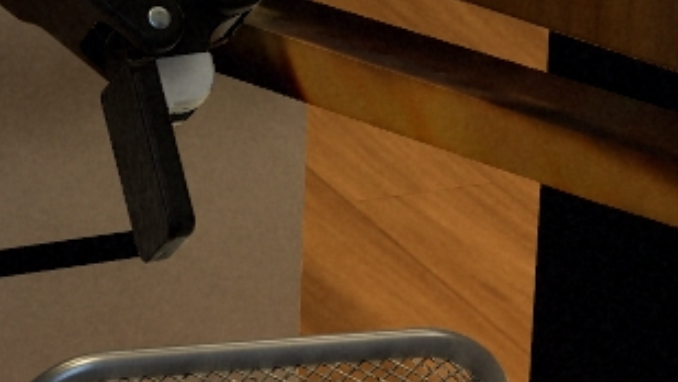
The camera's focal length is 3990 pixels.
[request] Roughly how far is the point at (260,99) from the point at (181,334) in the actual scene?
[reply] Approximately 0.15 meters.
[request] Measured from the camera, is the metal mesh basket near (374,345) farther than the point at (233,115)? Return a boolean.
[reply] False
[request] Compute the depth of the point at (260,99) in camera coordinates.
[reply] Depth: 2.26 meters.
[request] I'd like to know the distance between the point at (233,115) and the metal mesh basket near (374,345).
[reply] Roughly 1.49 meters.
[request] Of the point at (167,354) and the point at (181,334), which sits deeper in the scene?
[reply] The point at (181,334) is further away.
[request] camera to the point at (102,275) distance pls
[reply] The camera is 2.25 meters from the point at (102,275).
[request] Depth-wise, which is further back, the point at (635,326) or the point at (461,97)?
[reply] The farther one is the point at (635,326).
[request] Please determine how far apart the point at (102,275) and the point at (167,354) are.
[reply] The distance is about 1.50 meters.
